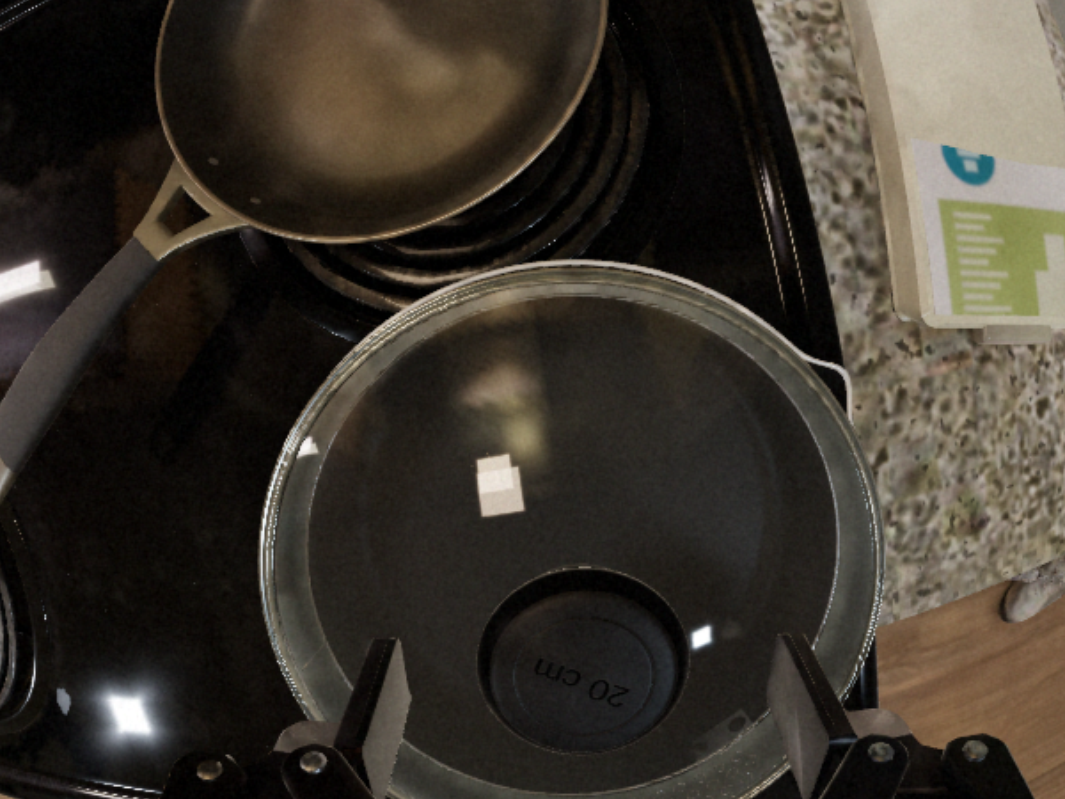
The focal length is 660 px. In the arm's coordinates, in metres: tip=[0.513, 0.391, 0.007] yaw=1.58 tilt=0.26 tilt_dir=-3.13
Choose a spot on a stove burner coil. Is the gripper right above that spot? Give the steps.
Stove burner coil: at (574, 164)
Spot straight below the gripper: (587, 613)
Gap right in the picture ≈ -0.001 m
Gap up in the picture ≈ 0.159 m
Picture right, in the arm's axes = (cos(yaw), sin(yaw)) = (cos(1.58), sin(1.58)) = (-0.009, 1.000)
Picture up, in the arm's axes = (-sin(yaw), cos(yaw)) = (-1.000, -0.009)
Move = gap right × picture right + gap up × picture up = -0.001 × (-0.009, 1.000) + 0.159 × (-1.000, -0.009) = (-0.159, -0.002) m
Goal = tip + move = (0.513, 0.391) + (-0.159, -0.002) = (0.354, 0.389) m
Length of the move = √((-0.159)² + (-0.002)²) = 0.159 m
Lined up (within 0.02 m)? 0.159 ≥ 0.02, so no
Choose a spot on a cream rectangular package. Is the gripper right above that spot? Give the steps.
Cream rectangular package: at (955, 151)
Spot straight below the gripper: (587, 613)
Gap right in the picture ≈ 0.202 m
Gap up in the picture ≈ 0.177 m
Picture right, in the arm's axes = (cos(yaw), sin(yaw)) = (cos(1.58), sin(1.58)) = (-0.009, 1.000)
Picture up, in the arm's axes = (-sin(yaw), cos(yaw)) = (-1.000, -0.009)
Move = gap right × picture right + gap up × picture up = 0.202 × (-0.009, 1.000) + 0.177 × (-1.000, -0.009) = (-0.179, 0.200) m
Goal = tip + move = (0.513, 0.391) + (-0.179, 0.200) = (0.334, 0.591) m
Length of the move = √((-0.179)² + 0.200²) = 0.268 m
Lined up (within 0.02 m)? 0.268 ≥ 0.02, so no
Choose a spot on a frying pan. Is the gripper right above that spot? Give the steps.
Frying pan: at (281, 70)
Spot straight below the gripper: (587, 613)
Gap right in the picture ≈ -0.146 m
Gap up in the picture ≈ 0.213 m
Picture right, in the arm's axes = (cos(yaw), sin(yaw)) = (cos(1.58), sin(1.58)) = (-0.009, 1.000)
Picture up, in the arm's axes = (-sin(yaw), cos(yaw)) = (-1.000, -0.009)
Move = gap right × picture right + gap up × picture up = -0.146 × (-0.009, 1.000) + 0.213 × (-1.000, -0.009) = (-0.212, -0.148) m
Goal = tip + move = (0.513, 0.391) + (-0.212, -0.148) = (0.301, 0.243) m
Length of the move = √((-0.212)² + (-0.148)²) = 0.259 m
Lined up (within 0.02 m)? 0.259 ≥ 0.02, so no
